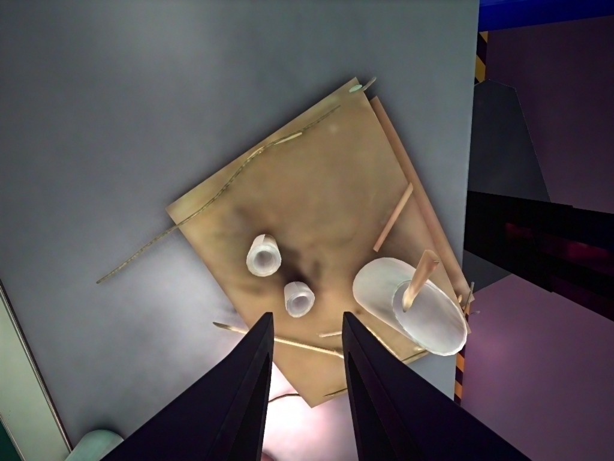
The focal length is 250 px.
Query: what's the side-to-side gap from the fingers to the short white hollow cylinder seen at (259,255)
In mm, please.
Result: left: 24
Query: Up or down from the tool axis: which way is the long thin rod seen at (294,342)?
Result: down
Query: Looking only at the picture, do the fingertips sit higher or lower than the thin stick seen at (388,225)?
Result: lower
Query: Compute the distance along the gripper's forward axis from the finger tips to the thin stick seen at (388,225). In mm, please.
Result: 55
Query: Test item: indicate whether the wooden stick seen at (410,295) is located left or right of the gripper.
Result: right
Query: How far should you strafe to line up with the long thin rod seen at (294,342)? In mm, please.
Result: left: 8
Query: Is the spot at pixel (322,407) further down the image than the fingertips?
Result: yes
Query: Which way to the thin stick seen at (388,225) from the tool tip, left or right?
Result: right
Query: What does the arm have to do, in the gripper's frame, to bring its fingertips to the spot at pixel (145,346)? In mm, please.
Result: left: 113, down: 68, forward: 50
